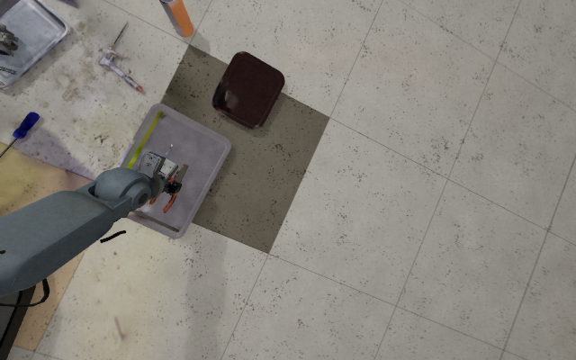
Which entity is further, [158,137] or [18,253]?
[158,137]

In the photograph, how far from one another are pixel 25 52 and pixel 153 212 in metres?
0.680

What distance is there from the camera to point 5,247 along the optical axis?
300 millimetres

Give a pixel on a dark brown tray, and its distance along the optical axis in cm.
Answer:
(256, 89), 82.6 cm

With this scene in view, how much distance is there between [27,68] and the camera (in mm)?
712

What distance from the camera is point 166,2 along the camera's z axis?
2.128 ft

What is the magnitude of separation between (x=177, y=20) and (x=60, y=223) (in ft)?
2.320

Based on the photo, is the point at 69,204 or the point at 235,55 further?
the point at 235,55

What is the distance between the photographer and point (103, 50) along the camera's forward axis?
29.50 inches

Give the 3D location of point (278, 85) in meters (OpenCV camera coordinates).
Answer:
(-0.036, -0.366, 0.837)

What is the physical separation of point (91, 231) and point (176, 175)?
0.406 meters

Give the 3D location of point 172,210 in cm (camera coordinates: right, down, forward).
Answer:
(-42.6, 11.1, 80.0)

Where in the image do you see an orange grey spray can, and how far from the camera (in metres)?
(186, 29), 0.773 metres

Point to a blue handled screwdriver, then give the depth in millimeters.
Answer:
(18, 132), 711 millimeters

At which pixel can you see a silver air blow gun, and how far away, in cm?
(133, 85), 76.2 cm

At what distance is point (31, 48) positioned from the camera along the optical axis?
28.97 inches

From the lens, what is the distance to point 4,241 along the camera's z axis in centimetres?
30.5

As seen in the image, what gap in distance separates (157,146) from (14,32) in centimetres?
58.0

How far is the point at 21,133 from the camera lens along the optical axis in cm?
71.5

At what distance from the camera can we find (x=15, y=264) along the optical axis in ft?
0.969

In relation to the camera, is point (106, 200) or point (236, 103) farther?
point (236, 103)
